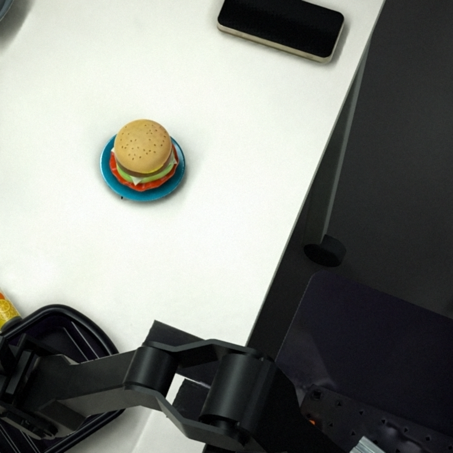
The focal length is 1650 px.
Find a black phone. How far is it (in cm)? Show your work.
Position in the image: (308, 22)
Edge pixels: (222, 3), (337, 40)
Apparent span = √((337 - 222)² + (40 - 3)²) = 121 px
True span ≈ 14.9 cm
Distance from the camera = focal length × true span / apparent span = 1650 × 14.9 / 121 = 203.2 cm
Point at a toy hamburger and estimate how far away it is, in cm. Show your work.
Position in the image: (142, 147)
Edge pixels: (114, 145), (171, 145)
Apparent span = 171 - 114 = 57 px
True span ≈ 6.6 cm
Distance from the camera = focal length × true span / apparent span = 1650 × 6.6 / 57 = 191.1 cm
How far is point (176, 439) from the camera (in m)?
1.80
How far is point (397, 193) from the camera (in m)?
2.77
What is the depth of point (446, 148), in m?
2.81
